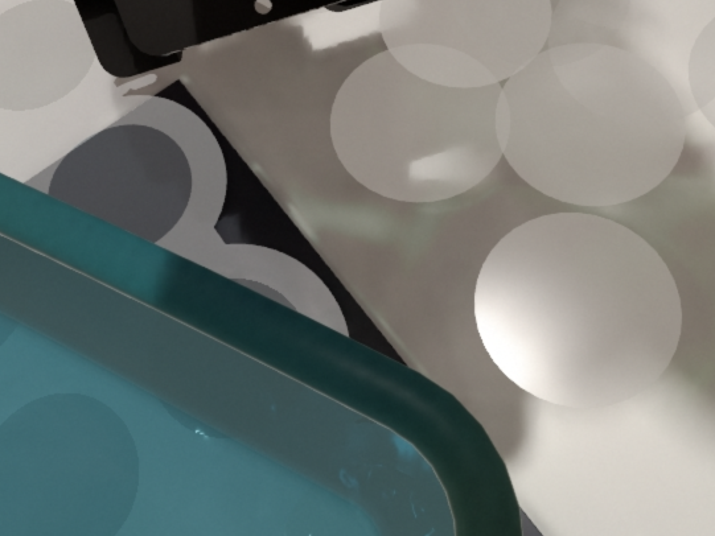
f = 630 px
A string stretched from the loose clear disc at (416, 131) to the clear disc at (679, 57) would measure 91 mm.
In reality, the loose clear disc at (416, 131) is 62 mm wide.
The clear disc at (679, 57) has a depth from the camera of 212 mm.
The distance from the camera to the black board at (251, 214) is 213 mm.
